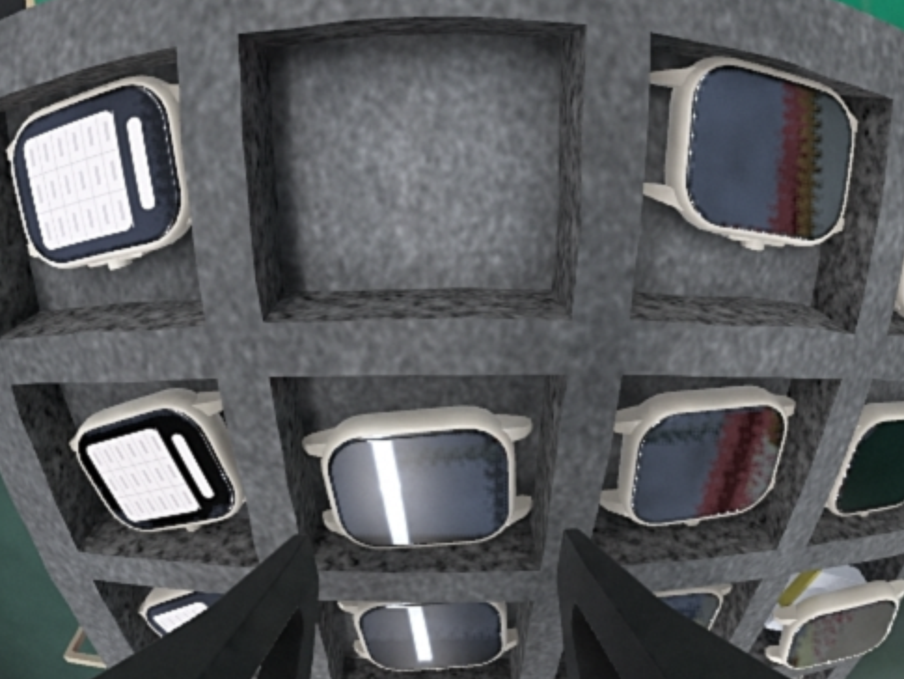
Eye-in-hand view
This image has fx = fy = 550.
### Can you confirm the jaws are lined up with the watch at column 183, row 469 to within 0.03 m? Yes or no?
no

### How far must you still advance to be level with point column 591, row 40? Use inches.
0.8 in

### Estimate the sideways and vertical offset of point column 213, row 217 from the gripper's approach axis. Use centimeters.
4.3 cm left and 6.3 cm up

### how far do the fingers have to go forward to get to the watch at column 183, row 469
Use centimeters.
2.8 cm

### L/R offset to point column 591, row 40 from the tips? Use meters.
0.026 m right

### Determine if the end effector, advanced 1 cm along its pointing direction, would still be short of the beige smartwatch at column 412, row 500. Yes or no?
yes

